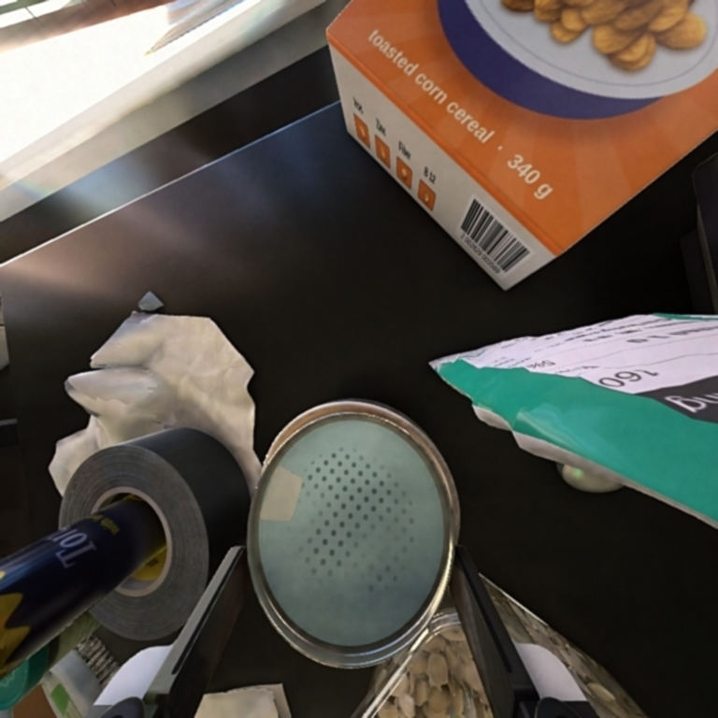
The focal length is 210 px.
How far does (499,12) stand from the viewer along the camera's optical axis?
11.3 cm

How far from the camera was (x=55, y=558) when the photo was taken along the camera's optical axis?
12.7cm

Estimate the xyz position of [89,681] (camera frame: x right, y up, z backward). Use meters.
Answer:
(-0.279, -0.333, -0.215)

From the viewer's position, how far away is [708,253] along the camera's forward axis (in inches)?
4.92

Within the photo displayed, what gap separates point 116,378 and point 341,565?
26.9 cm

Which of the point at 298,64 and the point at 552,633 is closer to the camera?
the point at 552,633

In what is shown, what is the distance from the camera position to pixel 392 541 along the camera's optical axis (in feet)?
0.280

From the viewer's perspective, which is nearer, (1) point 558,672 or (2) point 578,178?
(1) point 558,672

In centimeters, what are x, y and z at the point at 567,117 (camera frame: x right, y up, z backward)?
(10.7, 12.4, -10.7)

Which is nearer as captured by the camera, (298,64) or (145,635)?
(145,635)

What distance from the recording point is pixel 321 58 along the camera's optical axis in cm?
52.6

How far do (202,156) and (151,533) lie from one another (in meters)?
1.006

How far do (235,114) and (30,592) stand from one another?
3.184 feet

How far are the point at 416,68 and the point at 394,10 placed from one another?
4.1 cm

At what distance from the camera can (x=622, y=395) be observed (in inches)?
1.30

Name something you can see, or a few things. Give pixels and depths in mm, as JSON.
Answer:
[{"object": "white crumpled sheet", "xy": [192, 353], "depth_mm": 218}, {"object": "tin", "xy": [313, 569], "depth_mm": 83}]

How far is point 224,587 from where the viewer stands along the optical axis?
0.074 metres

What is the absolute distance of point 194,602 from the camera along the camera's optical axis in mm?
156
